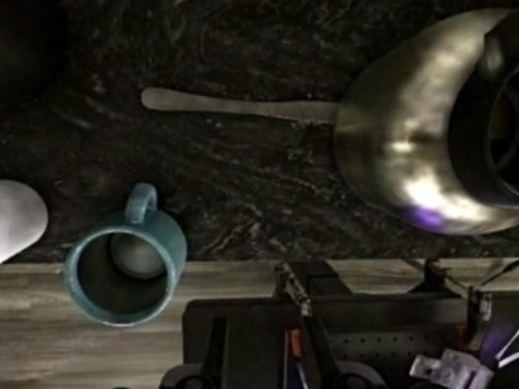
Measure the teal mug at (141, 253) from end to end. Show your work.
Actual size ≈ 10.3 cm
Edges: (81, 310), (175, 222)
Size in the image = √((175 - 81)² + (310 - 222)²) = 129 px
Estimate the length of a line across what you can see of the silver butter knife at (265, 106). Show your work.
Actual size ≈ 18.5 cm
Edges: (141, 97), (336, 112)
Size in the image = √((336 - 141)² + (112 - 97)²) = 196 px
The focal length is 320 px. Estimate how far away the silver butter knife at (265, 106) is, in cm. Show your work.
Distance = focal length × actual size / size in the image = 320 × 18.5 / 196 = 30.2 cm
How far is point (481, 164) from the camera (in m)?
0.18
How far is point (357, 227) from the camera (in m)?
0.34
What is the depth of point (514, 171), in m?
0.23
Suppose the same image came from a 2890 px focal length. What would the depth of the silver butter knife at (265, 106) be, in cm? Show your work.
Distance = focal length × actual size / size in the image = 2890 × 18.5 / 196 = 272.8 cm
